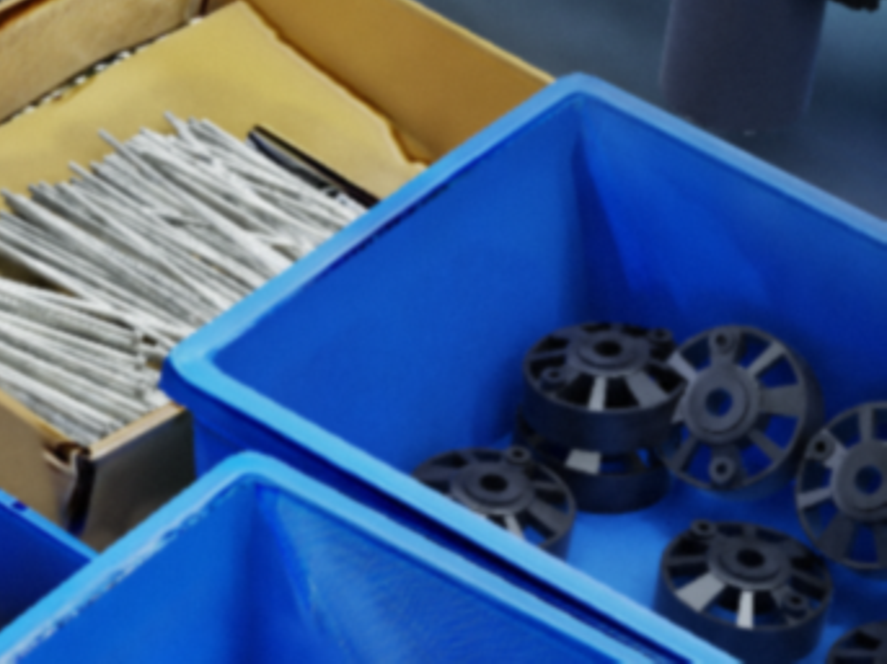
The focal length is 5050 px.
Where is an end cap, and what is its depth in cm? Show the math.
Position in the image: (748, 561)
Edges: (664, 548), (824, 628)
Apparent size = sqrt((824 - 664)^2 + (628 - 548)^2) = 179 px
Real size: about 7.6 cm
Distance = focal length * real size / apparent size = 5050 * 7.6 / 179 = 214.4 cm
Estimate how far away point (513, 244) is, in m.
2.189
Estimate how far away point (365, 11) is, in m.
2.352
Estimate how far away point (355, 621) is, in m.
1.960
